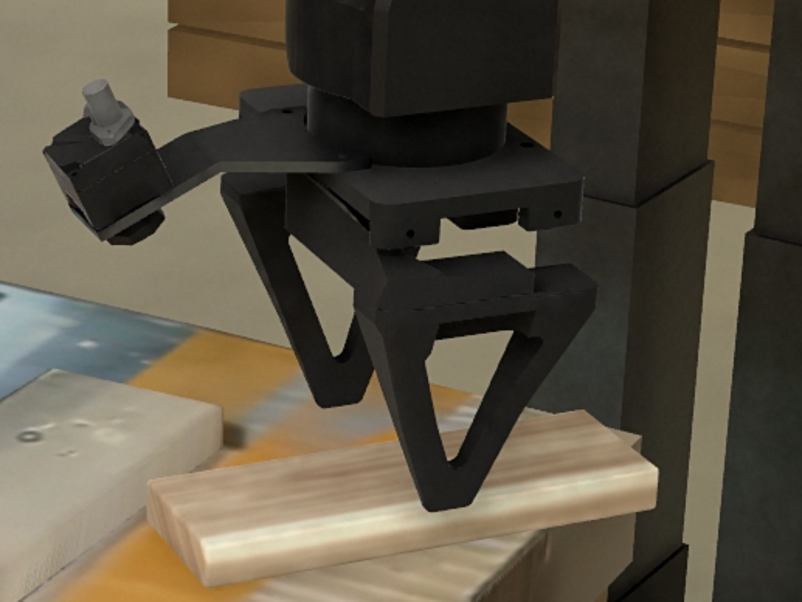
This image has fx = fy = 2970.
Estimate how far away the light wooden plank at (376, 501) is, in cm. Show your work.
Actual size ≈ 15.2 cm
Opposite edges: (161, 536), (645, 458)
Size in pixels = sqrt((645 - 161)^2 + (536 - 458)^2) = 490 px
Depth = focal length * actual size / size in pixels = 2970 * 15.2 / 490 = 92.1 cm
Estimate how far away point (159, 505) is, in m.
0.871
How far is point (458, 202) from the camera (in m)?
0.803
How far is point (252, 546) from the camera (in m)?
0.846
